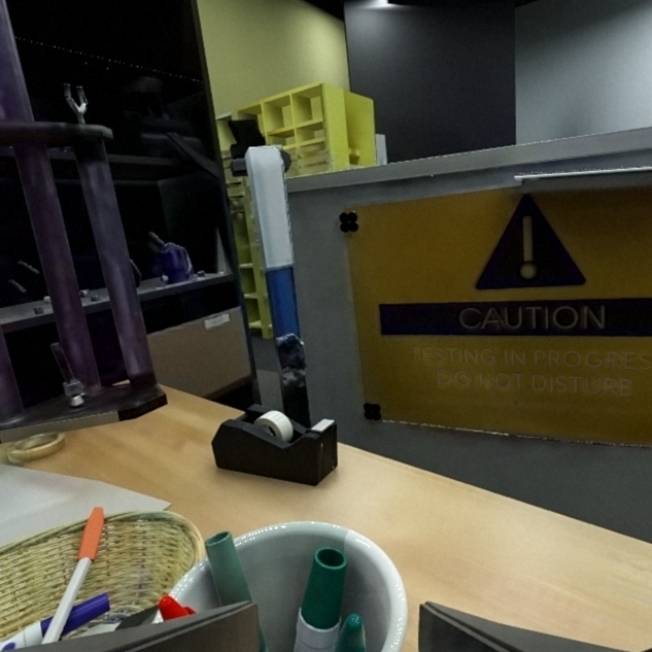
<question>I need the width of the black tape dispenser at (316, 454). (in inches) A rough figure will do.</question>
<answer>3</answer>
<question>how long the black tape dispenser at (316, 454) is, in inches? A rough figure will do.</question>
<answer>6</answer>
